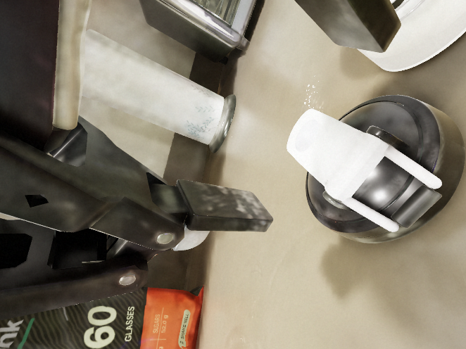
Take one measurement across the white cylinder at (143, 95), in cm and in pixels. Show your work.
Real size ~ 12.5 cm
Edge pixels: (133, 116), (159, 64)
Apparent size = sqrt((159 - 133)**2 + (116 - 64)**2) = 58 px
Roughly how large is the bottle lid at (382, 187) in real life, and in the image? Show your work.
Real size ~ 9.0 cm
Edge pixels: (367, 100), (392, 240)
Apparent size = sqrt((392 - 367)**2 + (240 - 100)**2) = 142 px
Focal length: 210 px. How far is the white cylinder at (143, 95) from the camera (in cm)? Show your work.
Depth = focal length * real size / apparent size = 210 * 12.5 / 58 = 45.3 cm
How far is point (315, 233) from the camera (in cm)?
18.4
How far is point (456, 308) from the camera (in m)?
0.10
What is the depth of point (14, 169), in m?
0.03
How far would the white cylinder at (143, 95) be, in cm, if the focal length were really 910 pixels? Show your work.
Depth = focal length * real size / apparent size = 910 * 12.5 / 58 = 196.1 cm
